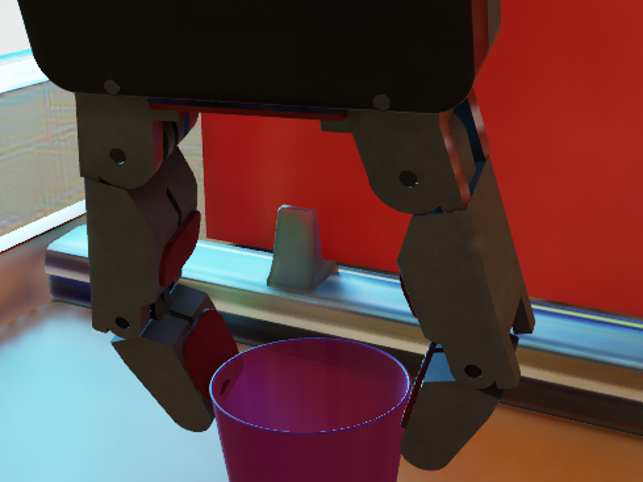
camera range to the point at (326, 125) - 33 cm
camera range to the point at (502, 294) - 36 cm
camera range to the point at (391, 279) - 101 cm
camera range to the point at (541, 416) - 87 cm
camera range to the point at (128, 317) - 41 cm
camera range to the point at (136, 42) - 34 cm
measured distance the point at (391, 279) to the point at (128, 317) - 62 cm
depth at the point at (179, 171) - 40 cm
